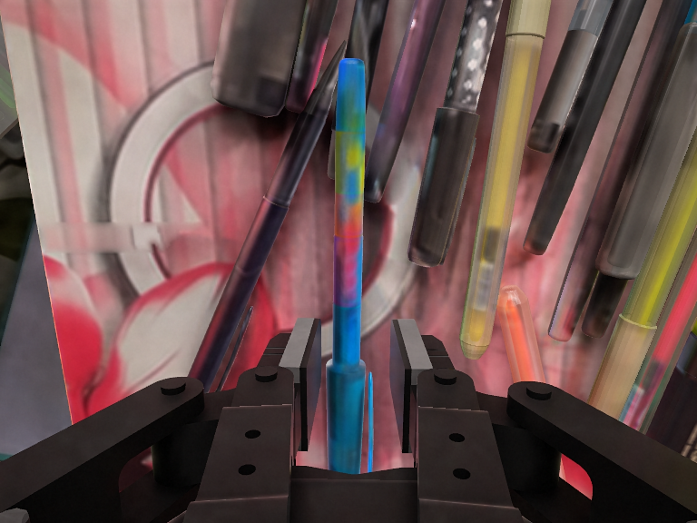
Input: Tell me which of the dark purple pen @ (289,177) and the spot at (24,483) sits nearer to the lens.
Output: The spot at (24,483).
Input: Tell me which of the thin yellow highlighter @ (482,269) and the spot at (520,388) sits nearer to the lens.
Output: The spot at (520,388).
Input: Tell me which of the spot at (104,439) and the blue multicolour pen @ (350,365) sits nearer to the lens.
Output: The spot at (104,439).
Input: How much distance separates the camera from the spot at (303,68)? (Unit: inches)
Output: Around 5.8 inches.
Input: Tell me if the spot at (692,421) is farther away than the spot at (220,507).
Output: Yep.
Input: What depth would a depth sensor at the camera report for the slim dark pen @ (407,84)? (Unit: inches)
Output: Around 5.9 inches.
Input: If I'm looking through this camera, how far away is the spot at (575,305)? (Unit: inches)
Output: Around 6.5 inches.
